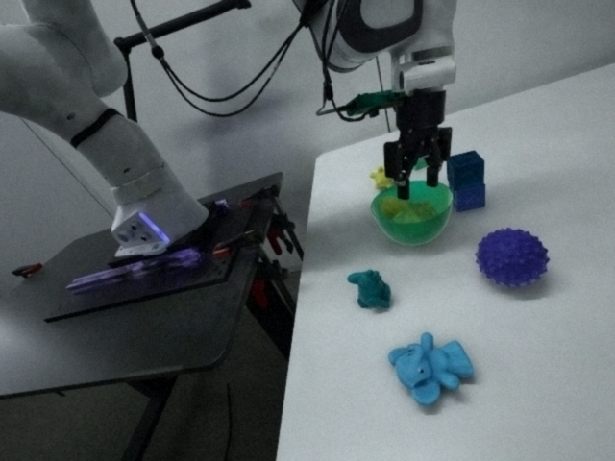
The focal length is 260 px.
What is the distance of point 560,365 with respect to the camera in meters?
0.305

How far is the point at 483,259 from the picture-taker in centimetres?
38.6

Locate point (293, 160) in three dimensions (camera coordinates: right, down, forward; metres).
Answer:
(-0.062, -0.311, 1.182)

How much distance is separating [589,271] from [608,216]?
5.42 inches

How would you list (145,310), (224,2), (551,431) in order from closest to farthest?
1. (551,431)
2. (145,310)
3. (224,2)

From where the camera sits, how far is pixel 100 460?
1.066m

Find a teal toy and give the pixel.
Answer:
(369, 297)

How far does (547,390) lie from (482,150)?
63.0cm

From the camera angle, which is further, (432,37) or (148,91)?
(148,91)

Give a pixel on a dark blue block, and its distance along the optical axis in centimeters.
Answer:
(458, 173), 51.8 centimeters

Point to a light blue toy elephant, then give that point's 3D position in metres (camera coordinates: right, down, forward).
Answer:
[451,358], at (0.177, 0.158, 0.326)

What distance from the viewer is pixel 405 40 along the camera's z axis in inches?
14.22

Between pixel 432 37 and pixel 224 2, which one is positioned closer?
pixel 432 37

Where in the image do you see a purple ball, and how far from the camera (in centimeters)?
(496, 254), 36.9 centimeters

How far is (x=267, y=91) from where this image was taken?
102.3 cm

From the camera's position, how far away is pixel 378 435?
0.311 meters

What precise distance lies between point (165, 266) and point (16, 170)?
1459mm

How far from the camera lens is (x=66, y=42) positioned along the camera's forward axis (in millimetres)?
401

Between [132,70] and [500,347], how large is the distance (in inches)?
54.10

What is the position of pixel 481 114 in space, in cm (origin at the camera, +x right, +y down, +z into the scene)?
(60.2, -39.9, 91.4)

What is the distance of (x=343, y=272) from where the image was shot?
0.541 meters
